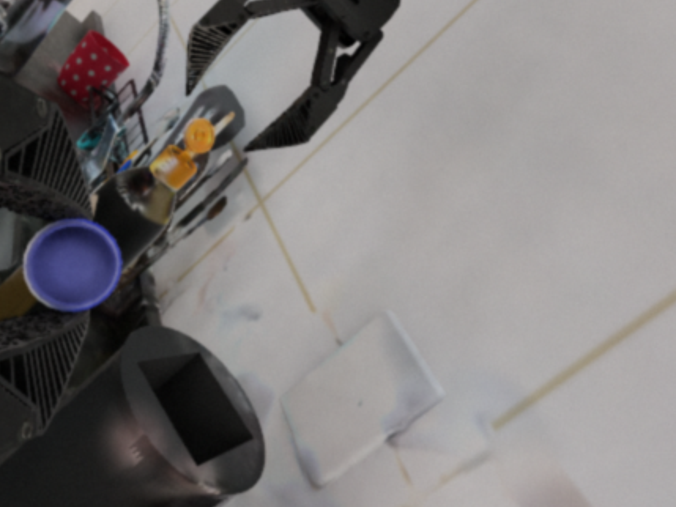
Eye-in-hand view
Q1. 0.4 metres — is the red dotted container seen at column 93, row 55 closer than that to the camera?
(A) Yes
(B) No
A1. B

Q2. Out of the dark grey container seen at column 136, row 490 and the spot at pixel column 385, row 410, which is closer in?
(A) the spot at pixel column 385, row 410
(B) the dark grey container seen at column 136, row 490
A2. B

Q3. The spot at pixel column 235, row 455 closer than 0.17 metres to the lens?
(A) No
(B) Yes
A3. A

Q4. How far back from the lens is the spot at pixel column 182, row 359?
(A) 0.61 metres
(B) 1.10 metres
(C) 0.34 metres
A4. C

Q5. Judging from the image, how far is the red dotted container seen at column 93, row 55 from the dark grey container seen at column 136, row 490?
(A) 0.42 metres
(B) 0.90 metres
(C) 0.20 metres
A5. B

Q6. Depth estimate for the spot at pixel column 326, row 451, please.
(A) 0.89 metres
(B) 0.11 metres
(C) 0.22 metres
(D) 0.44 metres
A6. D

Q7. What's the camera depth reading for the spot at pixel column 352, row 359?
(A) 0.91 metres
(B) 0.47 metres
A7. B

